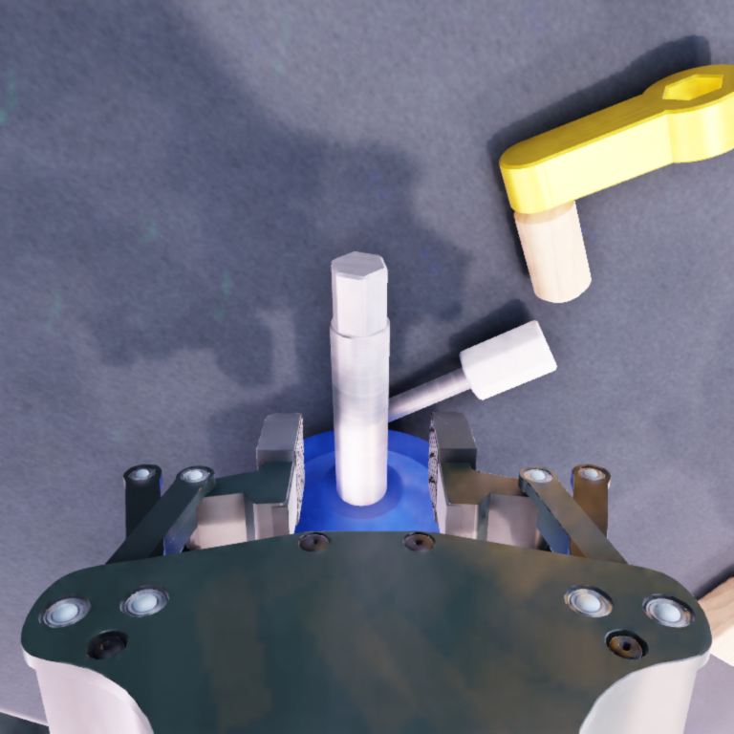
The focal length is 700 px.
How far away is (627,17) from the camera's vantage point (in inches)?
5.90

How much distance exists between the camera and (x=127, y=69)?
138mm

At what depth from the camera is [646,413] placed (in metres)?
0.22

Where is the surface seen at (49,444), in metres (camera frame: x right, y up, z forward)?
(-0.083, -0.020, 0.183)

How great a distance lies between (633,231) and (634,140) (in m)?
0.04

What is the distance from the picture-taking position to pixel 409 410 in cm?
18.8

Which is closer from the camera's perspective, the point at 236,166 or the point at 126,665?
the point at 126,665

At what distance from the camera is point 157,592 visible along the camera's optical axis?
9.7 centimetres

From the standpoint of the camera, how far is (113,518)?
0.657 feet

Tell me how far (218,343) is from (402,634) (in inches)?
4.11

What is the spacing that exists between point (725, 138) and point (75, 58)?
5.20 inches

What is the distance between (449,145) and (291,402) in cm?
7.8

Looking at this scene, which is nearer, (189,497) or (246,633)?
(246,633)

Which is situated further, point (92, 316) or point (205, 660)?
point (92, 316)

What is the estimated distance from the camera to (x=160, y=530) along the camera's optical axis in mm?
116

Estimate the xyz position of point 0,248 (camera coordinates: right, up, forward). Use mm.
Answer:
(-80, 26, 153)

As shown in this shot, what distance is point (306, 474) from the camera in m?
0.18
